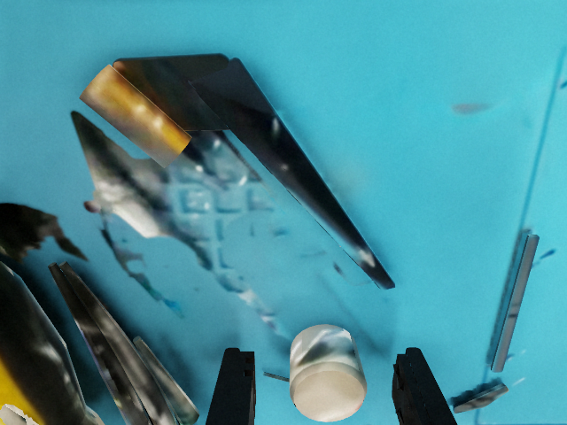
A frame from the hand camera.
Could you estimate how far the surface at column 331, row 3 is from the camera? 8 cm
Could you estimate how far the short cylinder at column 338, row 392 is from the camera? 11 cm
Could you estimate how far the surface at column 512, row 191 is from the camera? 10 cm
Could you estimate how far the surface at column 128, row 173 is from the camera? 10 cm
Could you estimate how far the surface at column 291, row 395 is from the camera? 11 cm
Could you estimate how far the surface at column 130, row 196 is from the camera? 10 cm
